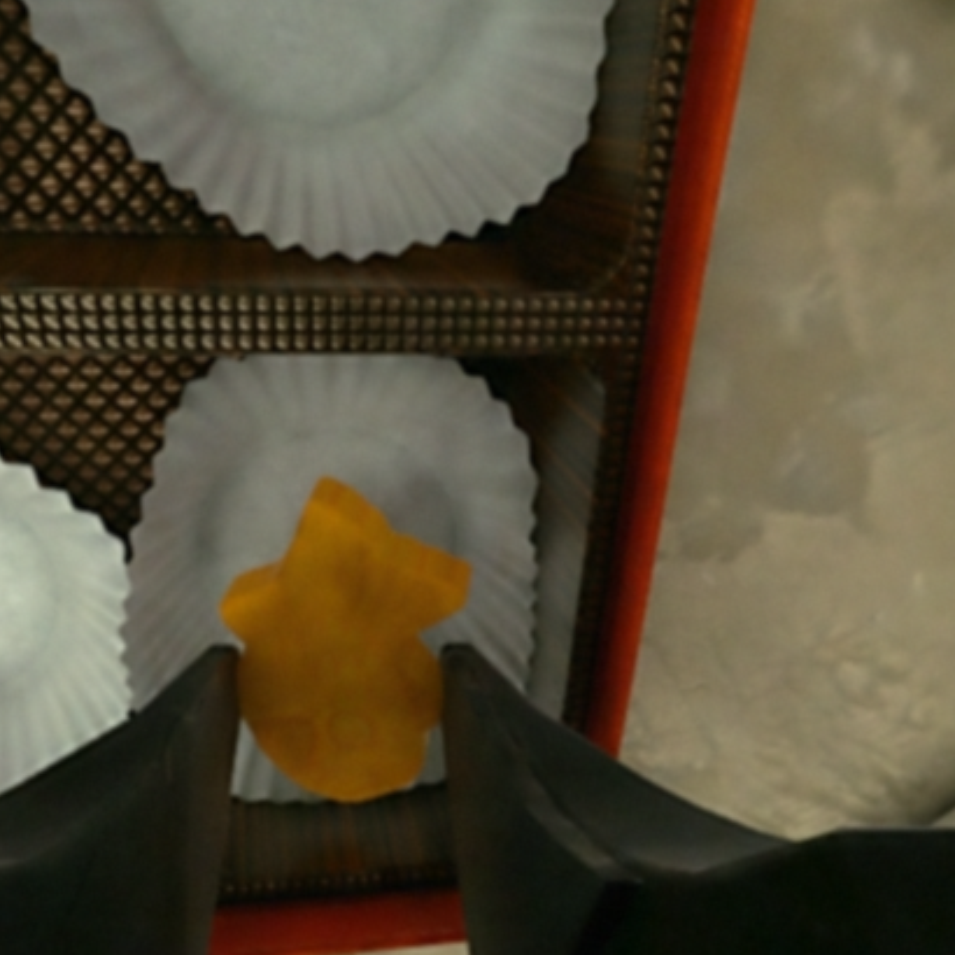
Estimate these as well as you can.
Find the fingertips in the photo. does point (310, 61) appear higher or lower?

higher

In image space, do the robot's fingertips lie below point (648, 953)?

no

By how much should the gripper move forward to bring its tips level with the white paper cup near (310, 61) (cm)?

6.7 centimeters

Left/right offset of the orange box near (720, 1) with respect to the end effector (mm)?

48 millimeters right

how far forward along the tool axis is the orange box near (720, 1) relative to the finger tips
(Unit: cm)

2.9 centimeters

